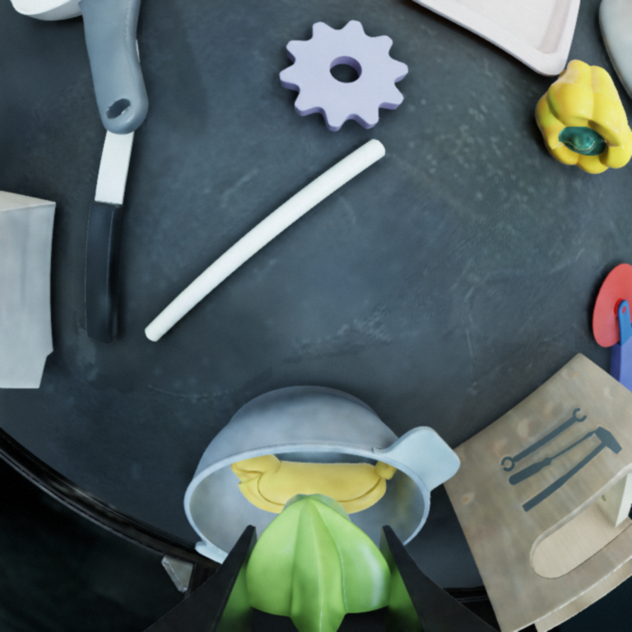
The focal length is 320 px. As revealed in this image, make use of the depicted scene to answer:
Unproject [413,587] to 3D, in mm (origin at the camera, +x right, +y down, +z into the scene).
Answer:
(27, 75, 63)

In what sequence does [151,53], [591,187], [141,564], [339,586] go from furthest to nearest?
[141,564]
[591,187]
[151,53]
[339,586]

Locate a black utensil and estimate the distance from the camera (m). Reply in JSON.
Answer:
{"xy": [99, 221], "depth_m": 0.118}

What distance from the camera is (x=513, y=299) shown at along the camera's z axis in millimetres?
150

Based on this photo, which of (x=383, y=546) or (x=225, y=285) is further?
(x=225, y=285)

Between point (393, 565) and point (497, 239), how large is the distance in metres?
0.15

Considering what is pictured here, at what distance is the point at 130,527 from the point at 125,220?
252 mm

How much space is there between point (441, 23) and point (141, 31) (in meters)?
0.15

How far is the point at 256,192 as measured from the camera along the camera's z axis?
0.13m

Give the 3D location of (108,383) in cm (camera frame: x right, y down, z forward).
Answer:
(-12.6, 4.1, 16.2)

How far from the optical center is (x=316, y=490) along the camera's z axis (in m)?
0.15

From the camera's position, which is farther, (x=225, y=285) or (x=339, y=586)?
(x=225, y=285)

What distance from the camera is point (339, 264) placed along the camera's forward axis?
0.14 metres

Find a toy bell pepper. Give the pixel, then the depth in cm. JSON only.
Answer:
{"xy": [599, 153], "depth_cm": 9.3}

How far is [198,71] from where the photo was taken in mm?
107

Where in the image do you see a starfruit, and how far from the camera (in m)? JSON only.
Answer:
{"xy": [320, 541], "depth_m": 0.070}

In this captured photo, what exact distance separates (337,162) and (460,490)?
189 mm

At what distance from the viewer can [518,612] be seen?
0.08 meters

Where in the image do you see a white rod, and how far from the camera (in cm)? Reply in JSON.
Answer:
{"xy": [267, 226], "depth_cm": 12.6}

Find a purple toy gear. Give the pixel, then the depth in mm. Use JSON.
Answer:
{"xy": [375, 67], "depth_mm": 102}

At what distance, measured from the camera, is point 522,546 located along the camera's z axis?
104 millimetres

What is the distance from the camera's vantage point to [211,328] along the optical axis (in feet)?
0.50
